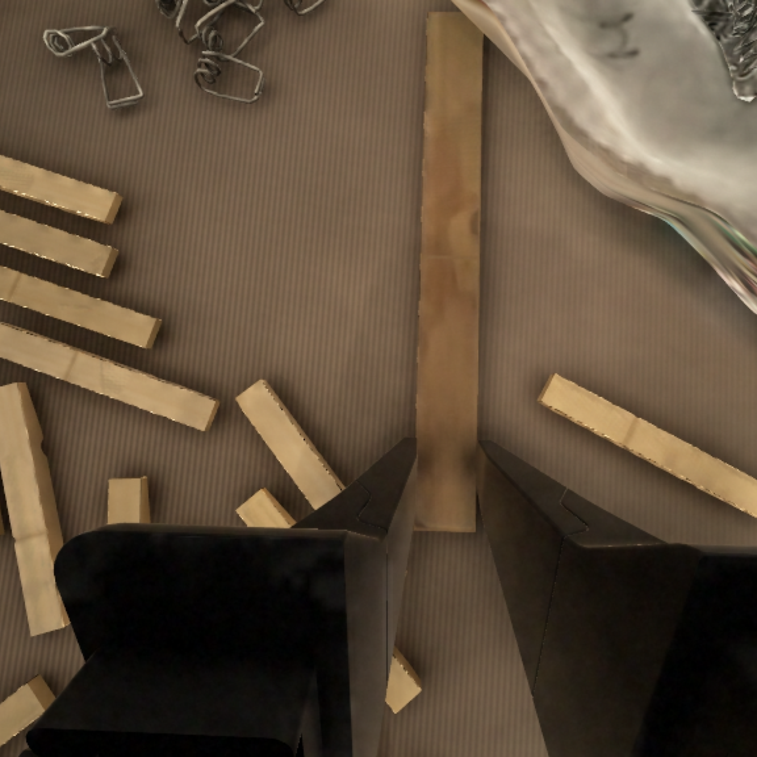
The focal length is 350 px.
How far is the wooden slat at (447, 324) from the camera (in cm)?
11.4
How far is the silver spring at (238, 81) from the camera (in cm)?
11.2
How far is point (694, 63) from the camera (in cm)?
10.5
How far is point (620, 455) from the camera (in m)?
0.111
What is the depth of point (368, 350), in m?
0.113
